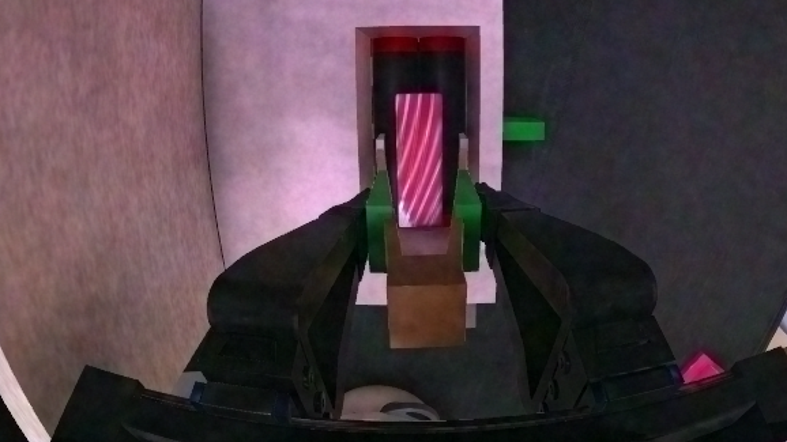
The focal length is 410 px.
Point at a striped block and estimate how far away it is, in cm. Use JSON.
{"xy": [424, 173], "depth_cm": 23.3}
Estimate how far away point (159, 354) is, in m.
0.126
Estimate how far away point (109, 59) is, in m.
0.107
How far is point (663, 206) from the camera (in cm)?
32.4
